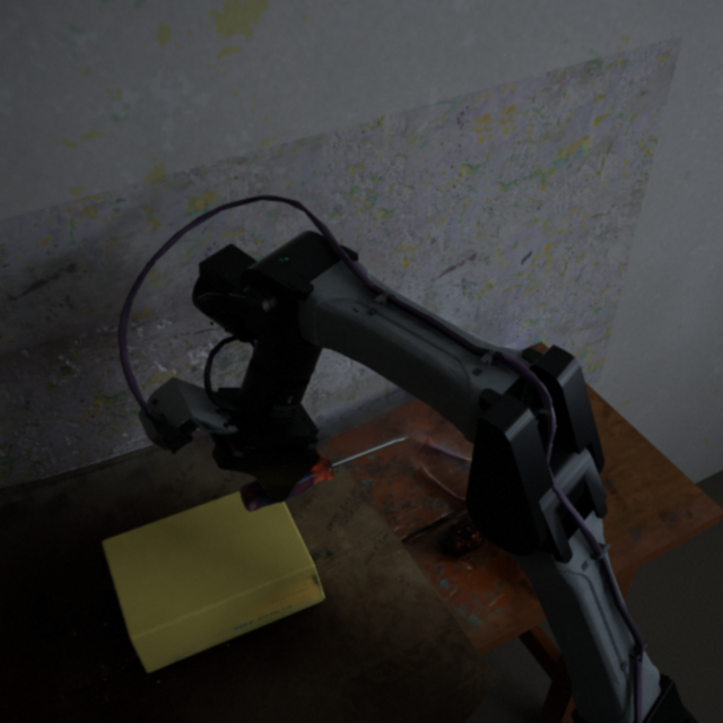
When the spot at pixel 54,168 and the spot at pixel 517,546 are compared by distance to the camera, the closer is the spot at pixel 517,546.
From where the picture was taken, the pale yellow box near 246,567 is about 88cm away.
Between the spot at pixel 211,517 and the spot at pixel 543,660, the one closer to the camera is the spot at pixel 211,517.
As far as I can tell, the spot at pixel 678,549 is 185cm from the camera.
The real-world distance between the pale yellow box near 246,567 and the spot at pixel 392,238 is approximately 42cm.
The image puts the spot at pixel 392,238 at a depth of 103cm.
